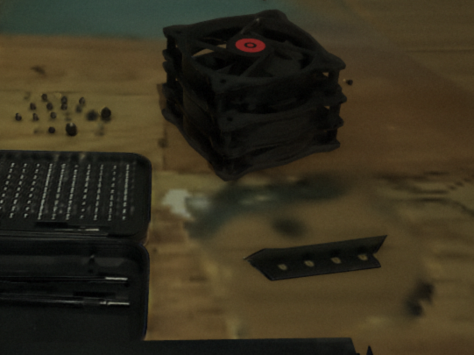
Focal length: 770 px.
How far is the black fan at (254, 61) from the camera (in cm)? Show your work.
True span ~ 12.7 cm
Opposite edges: (179, 74), (325, 50)
Span in the image = sqrt((325 - 179)**2 + (74 - 50)**2) = 148 px
Depth = focal length * true span / span in the image = 770 * 12.7 / 148 = 66.1 cm
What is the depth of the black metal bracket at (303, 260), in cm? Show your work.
True span ~ 9.3 cm
Opposite edges: (252, 266), (376, 252)
Span in the image = sqrt((376 - 252)**2 + (266 - 252)**2) = 125 px
Depth = focal length * true span / span in the image = 770 * 9.3 / 125 = 57.3 cm
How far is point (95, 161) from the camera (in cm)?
63.7
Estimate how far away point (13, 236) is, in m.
0.56
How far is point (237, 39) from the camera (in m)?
0.68
